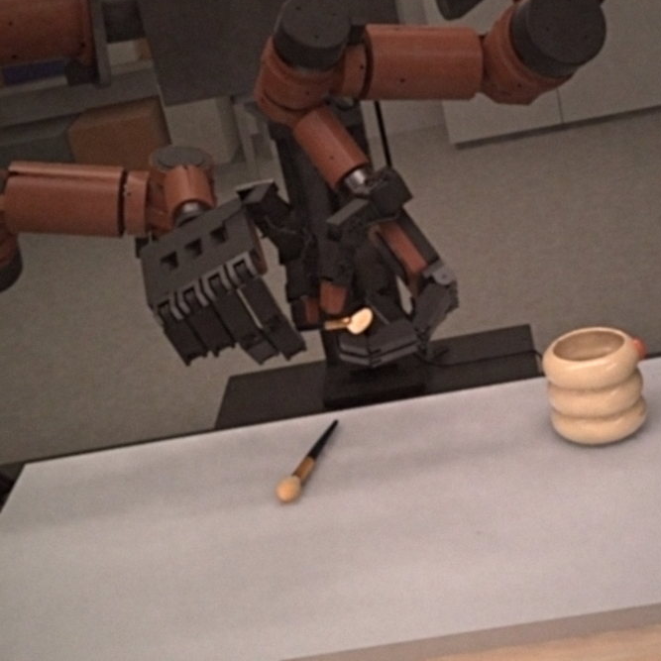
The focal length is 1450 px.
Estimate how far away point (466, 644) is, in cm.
130.5
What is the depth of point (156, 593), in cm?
146.9
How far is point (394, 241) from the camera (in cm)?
153.6
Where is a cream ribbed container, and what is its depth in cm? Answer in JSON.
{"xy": [601, 390], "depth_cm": 154.6}
